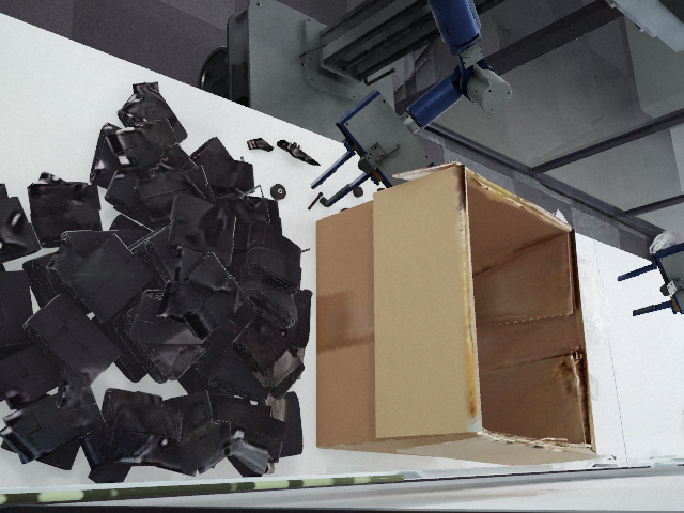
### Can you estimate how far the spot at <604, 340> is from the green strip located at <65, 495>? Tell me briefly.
I'd say 156.3 centimetres.

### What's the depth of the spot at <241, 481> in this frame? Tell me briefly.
About 62.5 centimetres.

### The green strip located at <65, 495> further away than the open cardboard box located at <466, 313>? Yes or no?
no

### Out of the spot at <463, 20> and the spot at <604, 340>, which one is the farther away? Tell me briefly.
It would be the spot at <604, 340>.

